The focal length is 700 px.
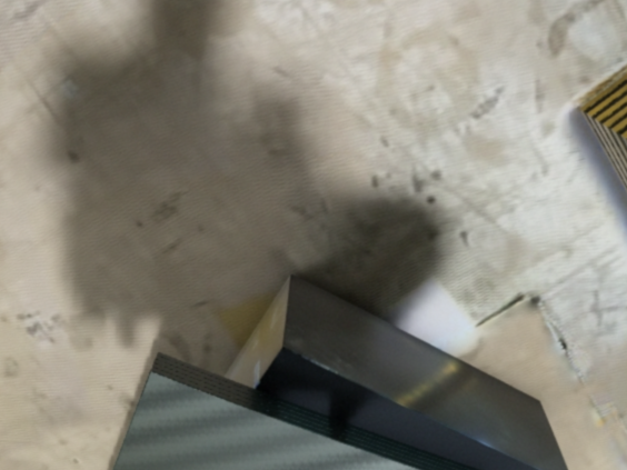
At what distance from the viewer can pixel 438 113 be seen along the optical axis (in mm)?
319

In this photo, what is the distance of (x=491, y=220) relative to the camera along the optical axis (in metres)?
0.338

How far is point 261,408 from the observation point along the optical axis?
0.279m

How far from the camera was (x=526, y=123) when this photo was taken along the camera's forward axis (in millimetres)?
320

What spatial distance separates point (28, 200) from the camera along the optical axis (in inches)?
13.26

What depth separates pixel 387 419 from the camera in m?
0.294

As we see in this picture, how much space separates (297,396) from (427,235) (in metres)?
0.106

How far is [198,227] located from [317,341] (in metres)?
0.088

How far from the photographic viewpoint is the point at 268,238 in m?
0.343

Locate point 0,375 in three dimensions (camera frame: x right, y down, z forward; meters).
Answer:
(-0.185, 0.083, 0.377)

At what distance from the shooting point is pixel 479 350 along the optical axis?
365 mm

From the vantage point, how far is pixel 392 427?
29.5cm

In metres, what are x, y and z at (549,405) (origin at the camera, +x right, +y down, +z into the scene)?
(0.138, 0.095, 0.377)

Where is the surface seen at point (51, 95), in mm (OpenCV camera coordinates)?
(-126, -70, 317)
